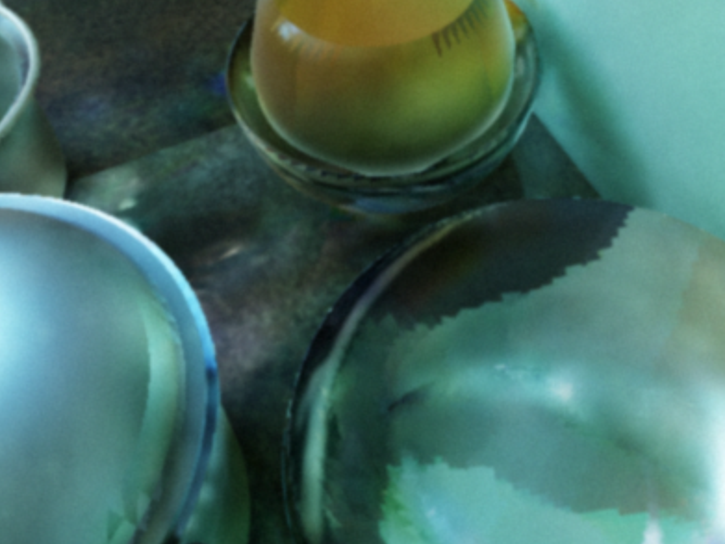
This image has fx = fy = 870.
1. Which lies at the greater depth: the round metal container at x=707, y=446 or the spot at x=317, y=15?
spot at x=317, y=15
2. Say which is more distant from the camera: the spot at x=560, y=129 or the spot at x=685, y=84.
spot at x=560, y=129
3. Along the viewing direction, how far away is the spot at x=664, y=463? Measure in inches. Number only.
15.9
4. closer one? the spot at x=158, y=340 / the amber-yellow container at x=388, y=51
spot at x=158, y=340
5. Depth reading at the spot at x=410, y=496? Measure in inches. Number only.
15.8
